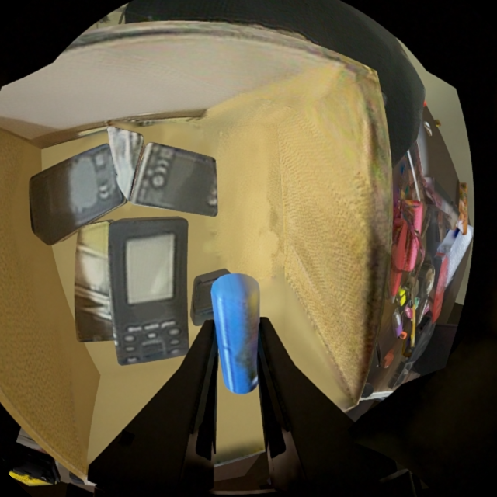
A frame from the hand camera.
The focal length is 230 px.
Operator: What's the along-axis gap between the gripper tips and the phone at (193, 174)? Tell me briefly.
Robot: The phone at (193, 174): 5.9 cm.
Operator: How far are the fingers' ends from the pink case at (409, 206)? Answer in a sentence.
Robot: The gap is 29.9 cm.
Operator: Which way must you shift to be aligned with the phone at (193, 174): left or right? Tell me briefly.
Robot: Left, that's it.
